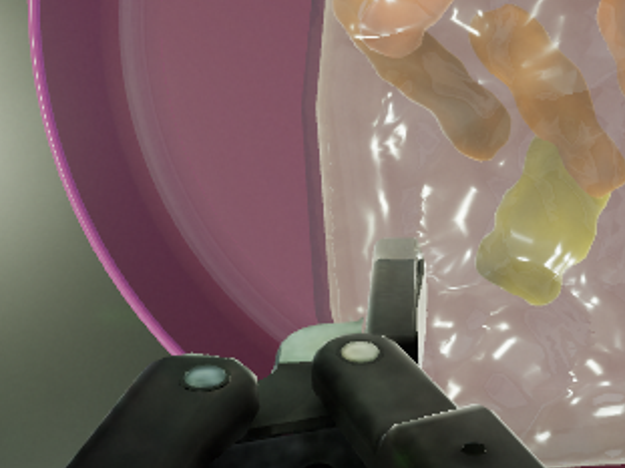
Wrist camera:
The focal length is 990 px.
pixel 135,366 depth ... 0.207 m
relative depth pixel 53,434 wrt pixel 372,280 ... 0.060 m
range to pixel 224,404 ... 0.114 m
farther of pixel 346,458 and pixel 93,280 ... Pixel 93,280
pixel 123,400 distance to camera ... 0.115 m
